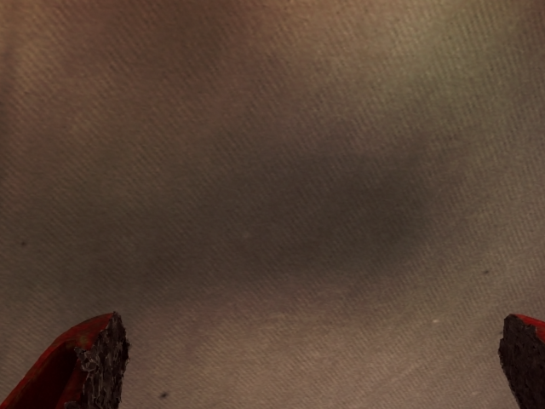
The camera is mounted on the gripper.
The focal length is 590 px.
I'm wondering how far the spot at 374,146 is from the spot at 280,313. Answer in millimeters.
52 mm

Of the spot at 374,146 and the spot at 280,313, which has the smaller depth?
the spot at 374,146

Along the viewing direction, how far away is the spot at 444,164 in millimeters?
136 mm

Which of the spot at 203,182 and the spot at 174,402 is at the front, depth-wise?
the spot at 203,182

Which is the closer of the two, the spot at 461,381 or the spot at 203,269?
the spot at 203,269

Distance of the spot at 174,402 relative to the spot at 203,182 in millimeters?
72 mm

